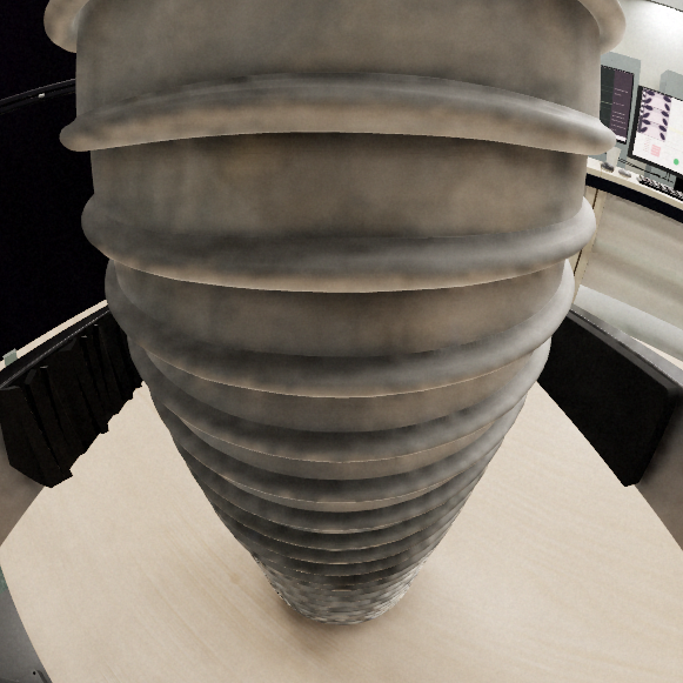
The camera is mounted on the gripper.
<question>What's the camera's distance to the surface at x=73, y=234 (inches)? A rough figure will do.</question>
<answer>43 in.</answer>
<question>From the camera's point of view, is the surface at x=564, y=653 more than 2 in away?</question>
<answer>Yep.</answer>
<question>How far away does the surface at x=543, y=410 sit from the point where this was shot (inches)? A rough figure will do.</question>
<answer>11 in.</answer>
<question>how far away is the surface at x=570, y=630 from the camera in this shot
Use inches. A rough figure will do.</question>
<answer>5 in.</answer>
